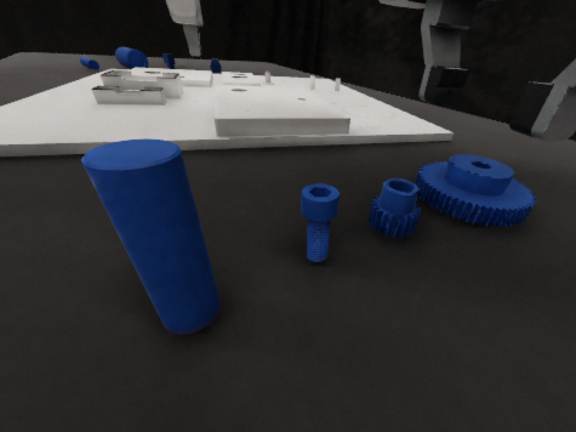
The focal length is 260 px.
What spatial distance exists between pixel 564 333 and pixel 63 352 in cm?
14.7

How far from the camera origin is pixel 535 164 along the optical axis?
0.187m

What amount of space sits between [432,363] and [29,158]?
0.794 ft

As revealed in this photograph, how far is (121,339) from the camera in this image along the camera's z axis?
0.258ft

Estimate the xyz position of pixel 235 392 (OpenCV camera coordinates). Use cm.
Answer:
(-1.2, 4.3, 6.4)

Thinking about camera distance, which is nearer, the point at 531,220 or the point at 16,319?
the point at 16,319

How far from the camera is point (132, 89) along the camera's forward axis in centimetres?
29.9

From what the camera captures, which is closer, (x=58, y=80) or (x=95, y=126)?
(x=95, y=126)

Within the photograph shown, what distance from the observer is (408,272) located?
0.306ft

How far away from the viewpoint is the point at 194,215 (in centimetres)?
6.3

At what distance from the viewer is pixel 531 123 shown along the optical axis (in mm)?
82

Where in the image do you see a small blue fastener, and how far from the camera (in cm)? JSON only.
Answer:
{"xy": [320, 200], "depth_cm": 8.1}

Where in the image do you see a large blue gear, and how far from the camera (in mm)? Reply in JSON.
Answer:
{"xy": [498, 194], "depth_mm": 120}

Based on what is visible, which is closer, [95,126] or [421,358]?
[421,358]

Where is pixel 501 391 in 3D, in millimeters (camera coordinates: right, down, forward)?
(56, 46, 57)

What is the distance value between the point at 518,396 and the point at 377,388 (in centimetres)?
3.7

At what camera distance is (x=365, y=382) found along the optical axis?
0.062 metres

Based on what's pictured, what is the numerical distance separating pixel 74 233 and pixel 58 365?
0.206ft

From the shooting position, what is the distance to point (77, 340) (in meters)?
0.079

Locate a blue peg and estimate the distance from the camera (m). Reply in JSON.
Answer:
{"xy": [130, 186], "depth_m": 0.051}

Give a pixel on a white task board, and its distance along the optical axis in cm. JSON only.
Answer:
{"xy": [288, 101], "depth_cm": 25.5}

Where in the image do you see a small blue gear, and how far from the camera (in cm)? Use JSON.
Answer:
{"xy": [405, 215], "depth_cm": 10.5}
